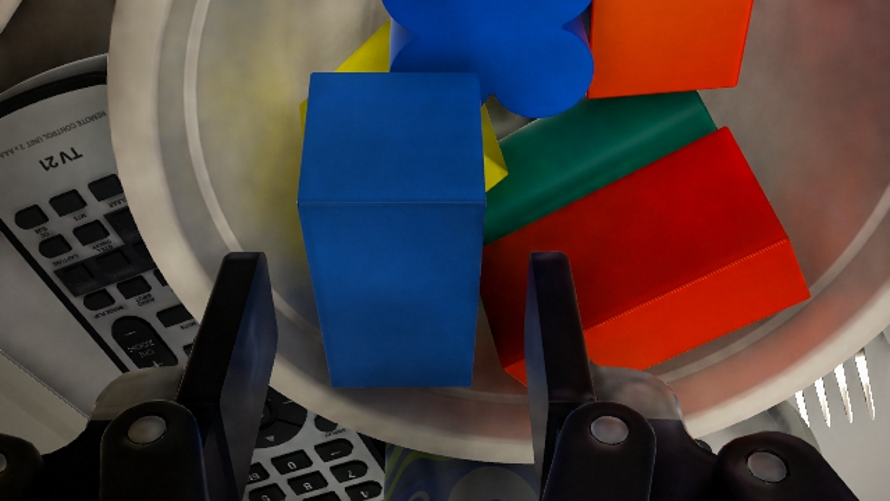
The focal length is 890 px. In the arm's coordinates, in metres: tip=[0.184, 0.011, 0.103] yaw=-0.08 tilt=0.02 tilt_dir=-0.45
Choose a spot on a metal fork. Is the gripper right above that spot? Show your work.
Metal fork: at (860, 368)
Spot straight below the gripper: (401, 201)
Error right in the image ≈ 0.124 m
Error up in the image ≈ -0.073 m
Image right, in the arm's axes = (cos(yaw), sin(yaw)) = (cos(-0.08), sin(-0.08)) = (0.997, -0.080)
Image up, in the arm's axes = (-sin(yaw), cos(yaw)) = (0.080, 0.997)
Move = error right × image right + error up × image up = 0.124 × (0.997, -0.080) + (-0.073) × (0.080, 0.997) = (0.118, -0.083) m
Target = tip + move = (0.184, 0.011) + (0.118, -0.083) = (0.302, -0.072) m
Distance to move = √(0.118² + (-0.083)²) = 0.144 m
Lined up (within 0.02 m)? 0.144 ≥ 0.02, so no
